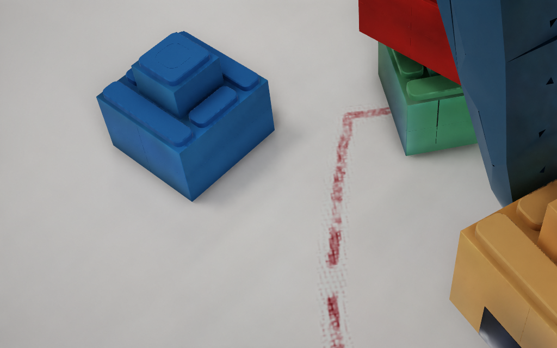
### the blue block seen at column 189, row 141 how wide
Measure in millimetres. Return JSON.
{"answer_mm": 39}

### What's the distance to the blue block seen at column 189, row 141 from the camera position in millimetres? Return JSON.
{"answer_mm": 217}

